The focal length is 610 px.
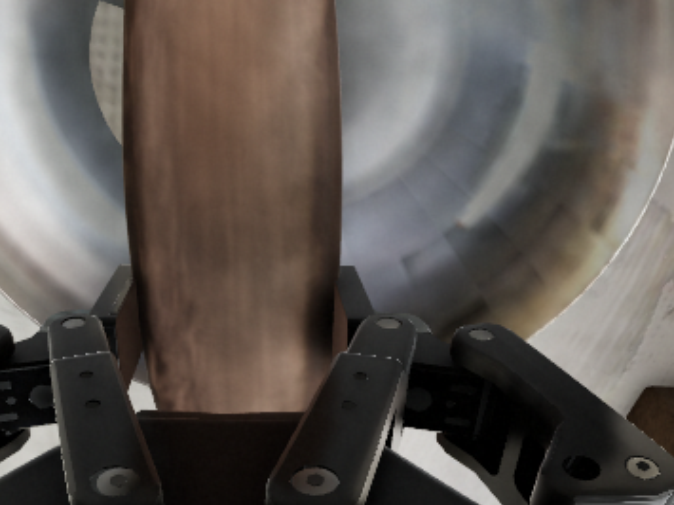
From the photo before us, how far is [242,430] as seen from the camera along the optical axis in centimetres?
9.2

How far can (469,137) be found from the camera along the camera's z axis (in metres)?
0.206

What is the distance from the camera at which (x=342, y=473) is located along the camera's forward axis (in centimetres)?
7.3

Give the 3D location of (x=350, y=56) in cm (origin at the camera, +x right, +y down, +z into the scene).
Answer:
(0.5, -6.5, 19.7)

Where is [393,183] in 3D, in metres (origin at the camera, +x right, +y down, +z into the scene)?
(0.020, -0.025, 0.218)

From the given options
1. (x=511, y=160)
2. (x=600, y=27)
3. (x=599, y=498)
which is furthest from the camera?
(x=511, y=160)

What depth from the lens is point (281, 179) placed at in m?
0.141

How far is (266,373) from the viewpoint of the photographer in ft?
0.510

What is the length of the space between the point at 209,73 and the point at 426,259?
117mm

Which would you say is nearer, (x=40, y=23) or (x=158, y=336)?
(x=158, y=336)

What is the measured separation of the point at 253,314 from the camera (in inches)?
5.90

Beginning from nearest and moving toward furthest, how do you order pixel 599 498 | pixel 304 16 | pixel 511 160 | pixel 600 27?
pixel 599 498 < pixel 304 16 < pixel 600 27 < pixel 511 160

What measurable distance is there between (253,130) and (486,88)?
97mm

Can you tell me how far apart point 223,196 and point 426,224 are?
0.324 ft

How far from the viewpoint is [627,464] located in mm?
81

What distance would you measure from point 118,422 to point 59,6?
0.165 metres

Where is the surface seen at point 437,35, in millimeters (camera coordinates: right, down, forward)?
(34, -71, 193)

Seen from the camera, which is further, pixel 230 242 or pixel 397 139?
pixel 397 139

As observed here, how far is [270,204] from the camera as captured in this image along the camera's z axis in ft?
0.467

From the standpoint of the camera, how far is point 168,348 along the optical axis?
5.94 inches

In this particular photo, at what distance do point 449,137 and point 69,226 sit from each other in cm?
14.2

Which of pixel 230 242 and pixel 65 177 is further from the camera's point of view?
pixel 65 177

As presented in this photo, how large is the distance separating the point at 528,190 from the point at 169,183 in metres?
0.124
